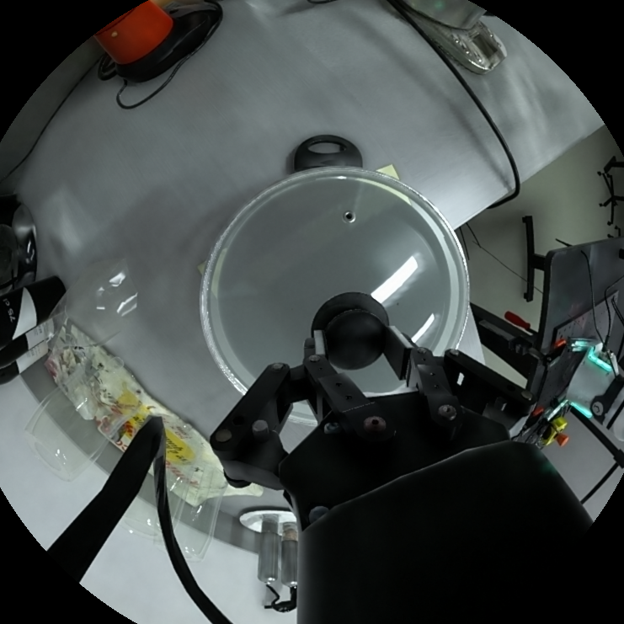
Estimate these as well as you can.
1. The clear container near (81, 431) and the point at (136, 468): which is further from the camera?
the clear container near (81, 431)
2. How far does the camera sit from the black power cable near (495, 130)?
around 19.4 cm
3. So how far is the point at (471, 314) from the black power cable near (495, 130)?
around 28.1 cm
